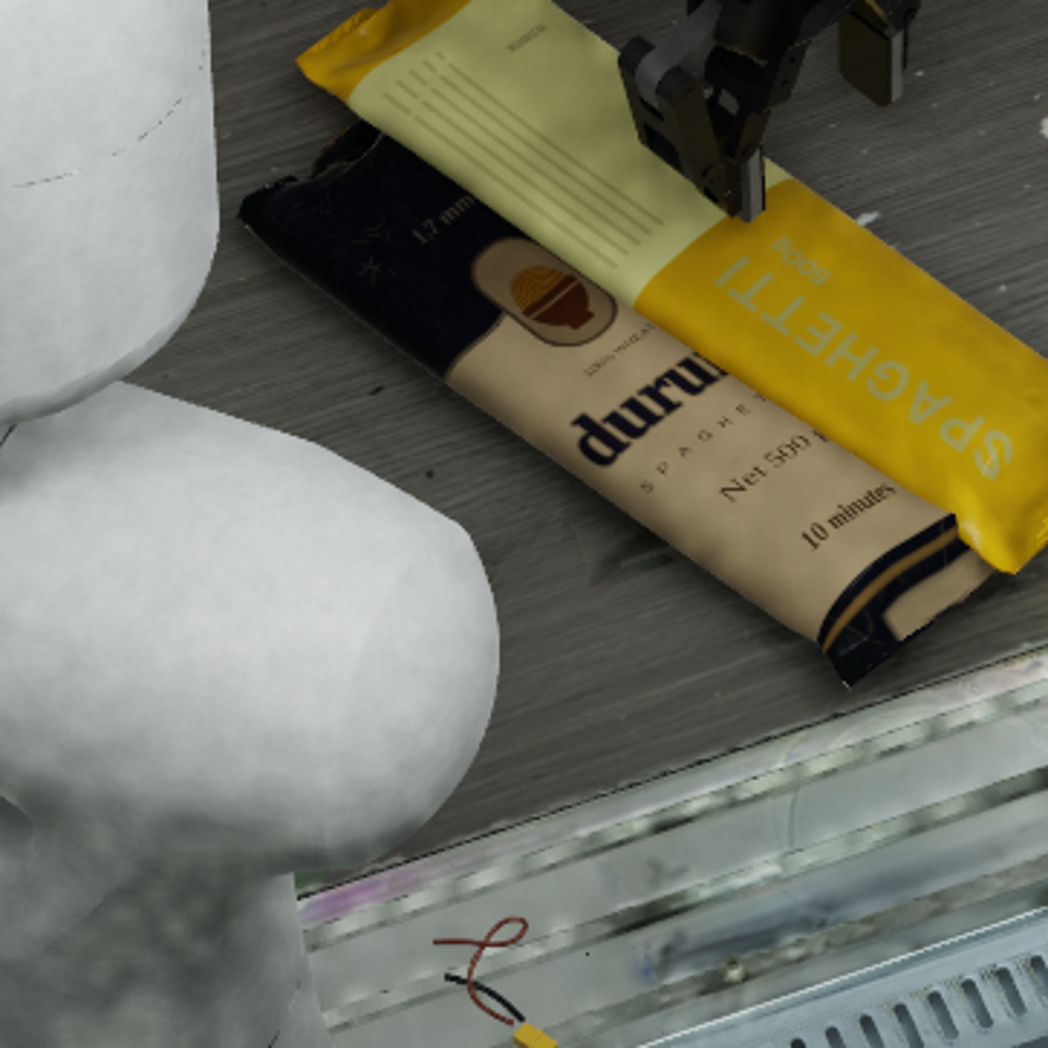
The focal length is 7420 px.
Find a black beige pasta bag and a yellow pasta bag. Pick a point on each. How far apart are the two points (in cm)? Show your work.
Black beige pasta bag: pixel (844, 558), depth ≈ 231.0 cm
Yellow pasta bag: pixel (601, 203), depth ≈ 240.2 cm
Gap across the image ≈ 13.4 cm
Depth gap = 240.2 - 231.0 = 9.2 cm
Distance = √(gap across the image² + depth gap²) = √(13.4² + 9.2²) = 16.3 cm
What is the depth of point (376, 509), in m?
1.883
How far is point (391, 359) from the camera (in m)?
2.412
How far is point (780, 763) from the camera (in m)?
2.304
